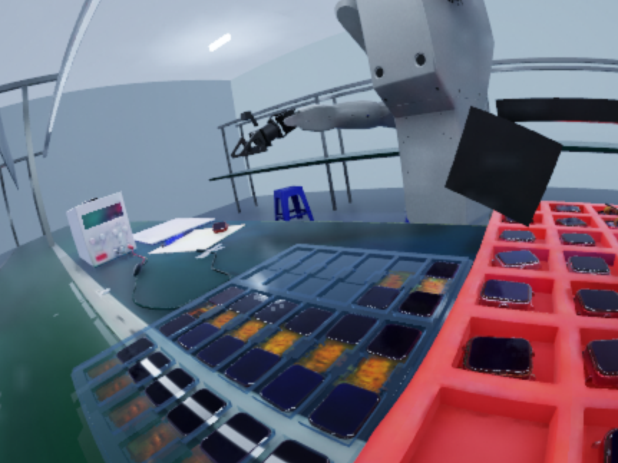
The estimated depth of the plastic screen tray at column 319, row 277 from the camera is 355 mm.
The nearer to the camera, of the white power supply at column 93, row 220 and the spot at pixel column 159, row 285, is the spot at pixel column 159, row 285.
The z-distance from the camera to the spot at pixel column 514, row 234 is 302 mm.
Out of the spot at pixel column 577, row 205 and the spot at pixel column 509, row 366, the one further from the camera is the spot at pixel column 577, row 205.
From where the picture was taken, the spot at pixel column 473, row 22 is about 567 mm away.
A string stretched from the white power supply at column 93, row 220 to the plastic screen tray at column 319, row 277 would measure 598 mm.
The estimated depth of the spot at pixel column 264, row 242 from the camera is 553 mm.
